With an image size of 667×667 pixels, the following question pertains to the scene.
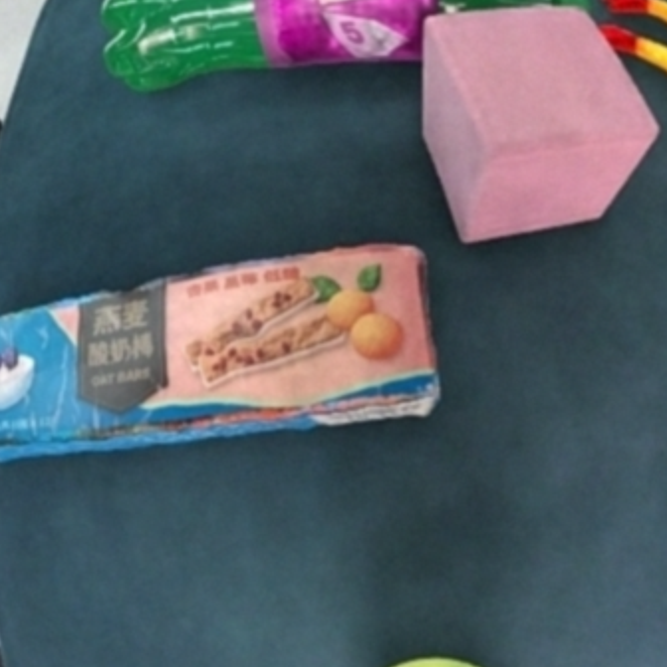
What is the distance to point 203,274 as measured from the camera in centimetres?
16.8

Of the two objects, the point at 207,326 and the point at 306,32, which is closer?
the point at 207,326

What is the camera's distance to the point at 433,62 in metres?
0.171

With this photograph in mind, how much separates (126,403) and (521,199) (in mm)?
160

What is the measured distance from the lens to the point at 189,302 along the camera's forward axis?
16.6 centimetres

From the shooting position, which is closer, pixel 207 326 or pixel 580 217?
pixel 207 326

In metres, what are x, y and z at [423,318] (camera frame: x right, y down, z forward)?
(0.028, -0.005, 0.157)

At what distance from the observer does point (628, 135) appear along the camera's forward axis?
0.475ft

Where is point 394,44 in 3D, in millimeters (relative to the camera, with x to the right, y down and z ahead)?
(25, -137, 212)

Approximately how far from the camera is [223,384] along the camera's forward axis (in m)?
0.158

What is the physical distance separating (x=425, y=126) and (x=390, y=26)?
0.051m

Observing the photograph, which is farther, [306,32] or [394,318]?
[306,32]

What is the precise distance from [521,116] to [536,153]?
0.014 meters

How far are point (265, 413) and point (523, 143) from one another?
4.63 inches

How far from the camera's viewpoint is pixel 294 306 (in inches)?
6.33

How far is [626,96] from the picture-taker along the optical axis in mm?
147

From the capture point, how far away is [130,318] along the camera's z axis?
17.0cm
